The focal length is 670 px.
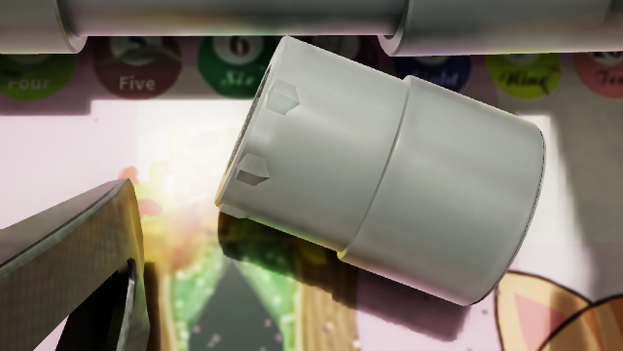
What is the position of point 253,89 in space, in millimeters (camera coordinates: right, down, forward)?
(-11, -17, 130)

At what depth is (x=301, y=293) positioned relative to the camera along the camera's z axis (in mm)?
121

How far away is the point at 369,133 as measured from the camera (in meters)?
0.097

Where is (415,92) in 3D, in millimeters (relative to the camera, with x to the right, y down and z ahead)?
(16, -13, 101)

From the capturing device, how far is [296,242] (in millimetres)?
123

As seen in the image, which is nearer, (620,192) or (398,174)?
(398,174)

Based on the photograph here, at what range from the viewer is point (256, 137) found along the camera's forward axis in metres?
0.096

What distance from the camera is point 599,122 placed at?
0.453 ft

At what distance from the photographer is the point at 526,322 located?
126 mm

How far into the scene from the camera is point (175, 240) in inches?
4.74

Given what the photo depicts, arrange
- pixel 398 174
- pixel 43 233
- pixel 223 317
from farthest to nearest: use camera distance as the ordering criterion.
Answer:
pixel 223 317 → pixel 398 174 → pixel 43 233

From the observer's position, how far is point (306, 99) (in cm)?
9.7

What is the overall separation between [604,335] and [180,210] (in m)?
0.083

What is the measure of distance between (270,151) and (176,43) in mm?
45

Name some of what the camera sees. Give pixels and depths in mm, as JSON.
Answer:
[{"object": "gray coupling", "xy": [343, 130], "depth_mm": 97}]

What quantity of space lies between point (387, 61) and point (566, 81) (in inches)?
1.50

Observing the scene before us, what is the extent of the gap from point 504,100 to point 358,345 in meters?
0.058

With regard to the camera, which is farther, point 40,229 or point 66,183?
point 66,183
